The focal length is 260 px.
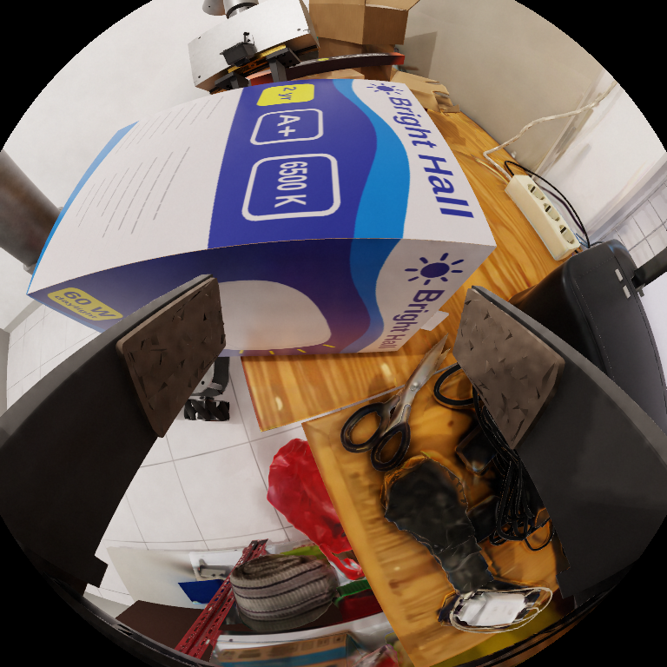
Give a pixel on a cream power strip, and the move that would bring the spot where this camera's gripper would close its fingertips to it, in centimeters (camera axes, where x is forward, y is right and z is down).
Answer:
[542,218], offset (21.2, 32.9, -17.7)

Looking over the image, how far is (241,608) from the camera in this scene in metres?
0.37

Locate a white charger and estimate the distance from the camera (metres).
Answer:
(458,600), 0.156 metres

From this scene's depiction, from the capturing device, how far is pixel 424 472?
0.20 metres

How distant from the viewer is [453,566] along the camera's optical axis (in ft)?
0.52

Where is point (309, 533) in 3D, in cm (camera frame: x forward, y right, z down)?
(51.5, -5.9, 49.7)

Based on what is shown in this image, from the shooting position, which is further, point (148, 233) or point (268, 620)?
point (268, 620)

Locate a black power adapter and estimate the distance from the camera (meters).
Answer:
(482, 440), 0.209 meters

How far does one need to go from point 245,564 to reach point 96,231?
78.8cm

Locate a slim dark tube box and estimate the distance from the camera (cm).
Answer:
(299, 69), 29.9 cm

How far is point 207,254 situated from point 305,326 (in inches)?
3.77

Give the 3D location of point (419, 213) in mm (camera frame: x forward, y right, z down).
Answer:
(90, 33, -47)

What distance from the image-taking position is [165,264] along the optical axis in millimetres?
90

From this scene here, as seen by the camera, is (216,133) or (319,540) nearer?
(216,133)

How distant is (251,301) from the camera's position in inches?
5.20

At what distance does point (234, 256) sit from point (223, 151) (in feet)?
0.23

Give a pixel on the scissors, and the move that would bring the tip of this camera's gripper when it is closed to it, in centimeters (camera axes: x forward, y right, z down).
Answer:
[427, 360], offset (16.6, 9.1, 3.3)

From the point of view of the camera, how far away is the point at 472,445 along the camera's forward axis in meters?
0.21

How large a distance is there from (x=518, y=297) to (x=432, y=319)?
17.3 cm

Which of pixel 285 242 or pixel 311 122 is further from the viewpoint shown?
pixel 311 122

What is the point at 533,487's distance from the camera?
0.567 ft

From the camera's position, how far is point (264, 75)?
28.0 cm
